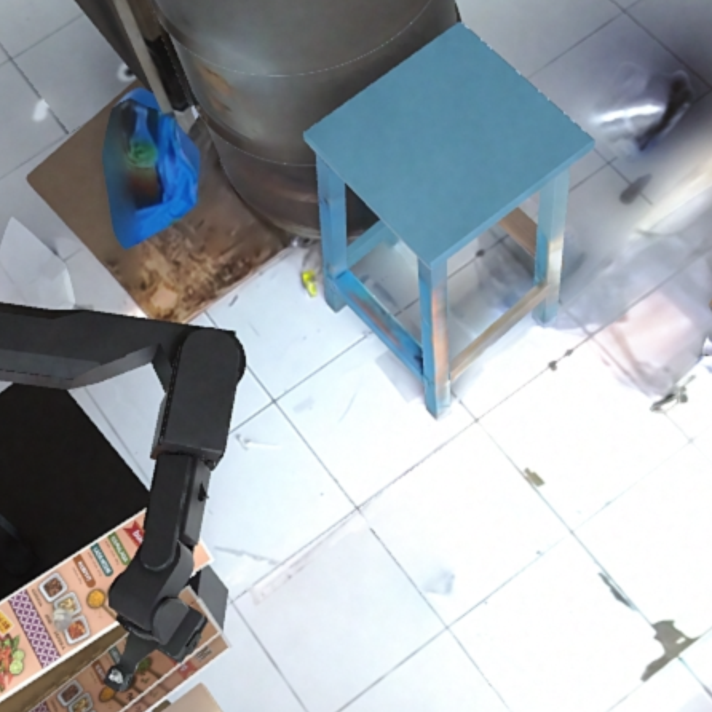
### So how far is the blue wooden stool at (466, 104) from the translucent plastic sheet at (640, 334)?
2.2 feet.

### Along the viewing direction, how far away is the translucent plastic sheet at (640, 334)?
9.1 feet.

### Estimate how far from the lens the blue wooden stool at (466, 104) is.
7.9 feet.

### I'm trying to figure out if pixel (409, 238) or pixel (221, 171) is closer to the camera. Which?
Pixel (409, 238).

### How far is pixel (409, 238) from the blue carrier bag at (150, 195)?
3.1 feet.

